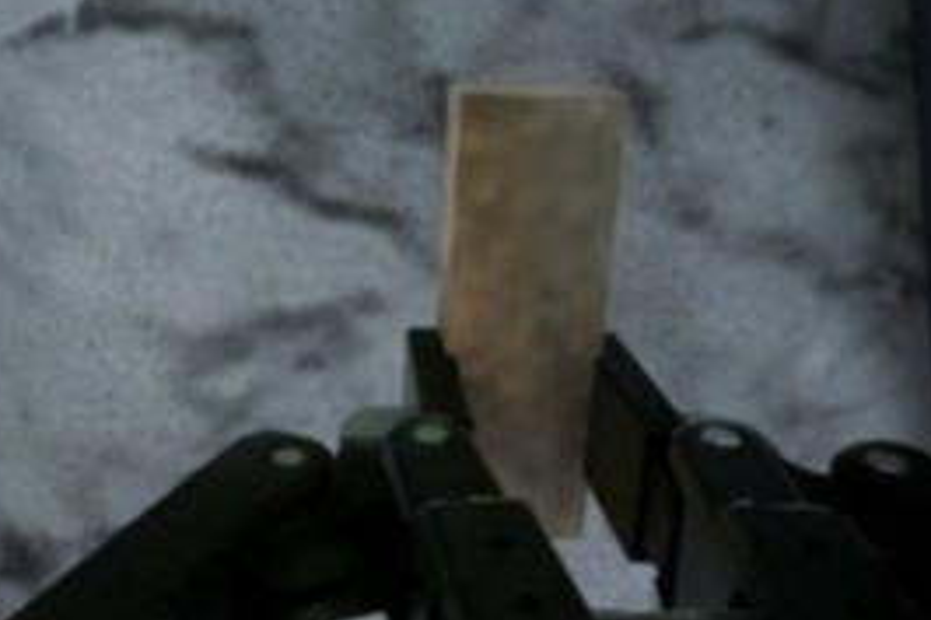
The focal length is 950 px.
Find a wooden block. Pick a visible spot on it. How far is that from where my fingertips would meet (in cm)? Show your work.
Where the fingertips would meet: at (505, 381), depth ≈ 16.9 cm
Wooden block: at (530, 348), depth ≈ 15.3 cm
Ahead = object depth - fingertip depth = 15.3 - 16.9 = -1.6 cm
Right of the fingertips ≈ 0.1 cm
Down from the fingertips ≈ -0.8 cm
Distance = √(ahead² + right² + down²) = √((-1.6)² + 0.1² + (-0.8)²) = 1.8 cm
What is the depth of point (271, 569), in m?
0.115
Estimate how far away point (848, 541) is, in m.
0.094
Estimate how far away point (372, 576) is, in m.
0.120
